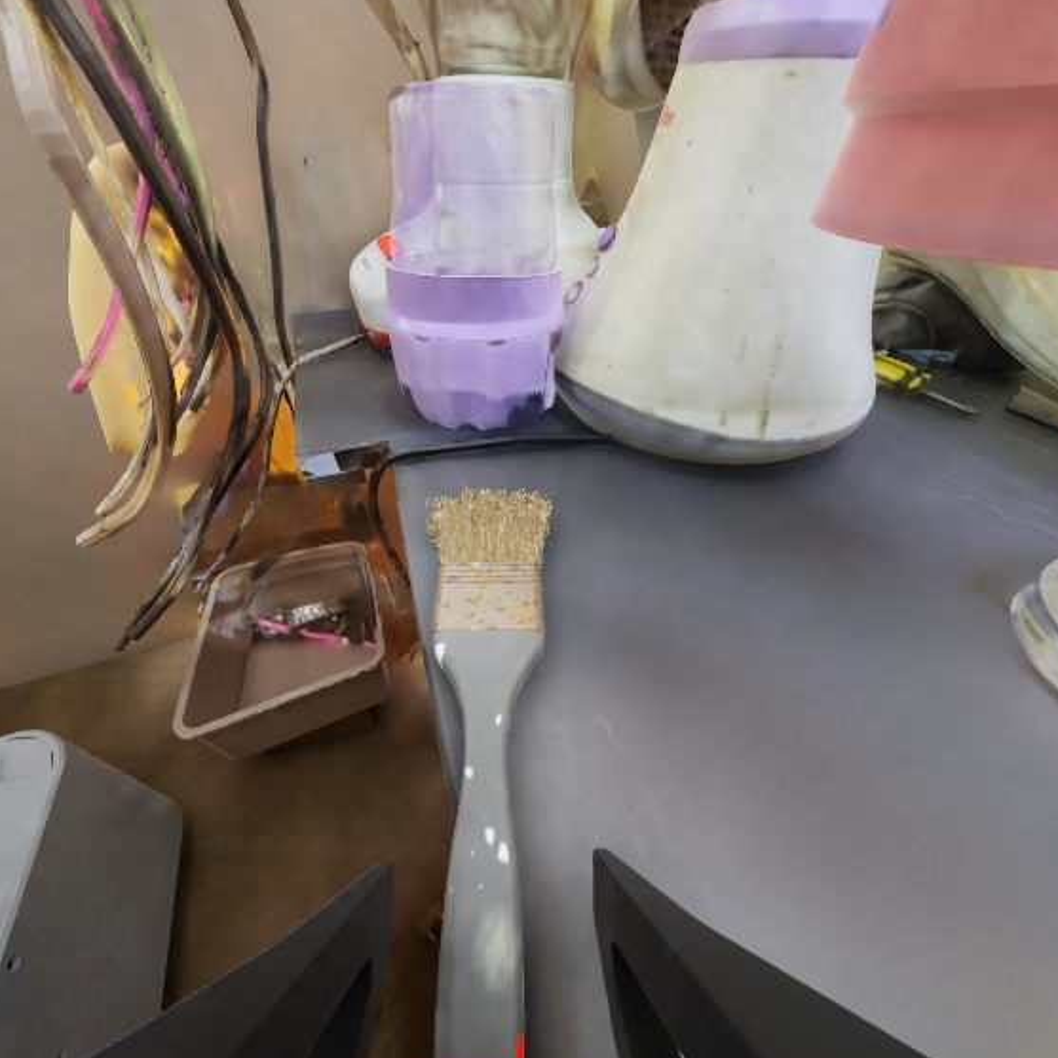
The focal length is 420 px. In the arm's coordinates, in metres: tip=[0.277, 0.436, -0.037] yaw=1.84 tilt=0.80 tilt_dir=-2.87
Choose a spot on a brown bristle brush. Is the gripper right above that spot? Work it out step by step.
Brown bristle brush: at (483, 644)
Going straight down, the gripper lands at: (493, 897)
Error right in the picture ≈ -0.004 m
Error up in the picture ≈ 0.064 m
Picture right, in the arm's axes = (cos(yaw), sin(yaw)) = (cos(1.84), sin(1.84)) = (-0.266, 0.964)
Picture up, in the arm's axes = (-sin(yaw), cos(yaw)) = (-0.964, -0.266)
Move = error right * picture right + error up * picture up = -0.004 * (-0.266, 0.964) + 0.064 * (-0.964, -0.266) = (-0.061, -0.021) m
Goal = tip + move = (0.277, 0.436) + (-0.061, -0.021) = (0.216, 0.415) m
Length of the move = sqrt((-0.061)^2 + (-0.021)^2) = 0.065 m
Lined up (within 0.02 m)? 0.065 >= 0.02, so no
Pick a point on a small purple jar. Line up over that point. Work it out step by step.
Small purple jar: at (437, 348)
Going straight down, the gripper lands at: (493, 897)
Error right in the picture ≈ -0.033 m
Error up in the picture ≈ 0.222 m
Picture right, in the arm's axes = (cos(yaw), sin(yaw)) = (cos(1.84), sin(1.84)) = (-0.266, 0.964)
Picture up, in the arm's axes = (-sin(yaw), cos(yaw)) = (-0.964, -0.266)
Move = error right * picture right + error up * picture up = -0.033 * (-0.266, 0.964) + 0.222 * (-0.964, -0.266) = (-0.205, -0.091) m
Goal = tip + move = (0.277, 0.436) + (-0.205, -0.091) = (0.072, 0.345) m
Length of the move = sqrt((-0.205)^2 + (-0.091)^2) = 0.224 m
Lined up already (within 0.02 m)? 0.224 >= 0.02, so no
